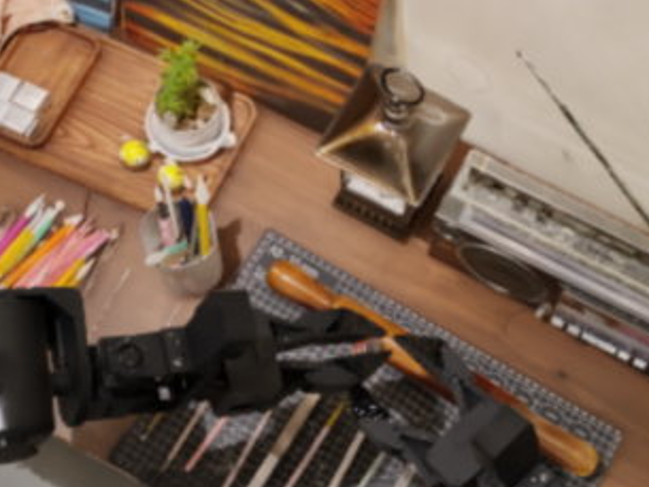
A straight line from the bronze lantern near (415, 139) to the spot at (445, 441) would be 0.31 m long.
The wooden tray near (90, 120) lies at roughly 1.54 m from the camera.
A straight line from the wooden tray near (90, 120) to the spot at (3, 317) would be 0.51 m long.
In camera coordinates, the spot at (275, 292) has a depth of 1.45 m.
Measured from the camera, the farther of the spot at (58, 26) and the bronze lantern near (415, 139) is the spot at (58, 26).
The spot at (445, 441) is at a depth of 1.17 m.
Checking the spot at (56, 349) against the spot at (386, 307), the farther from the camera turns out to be the spot at (386, 307).
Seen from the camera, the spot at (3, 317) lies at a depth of 1.07 m.
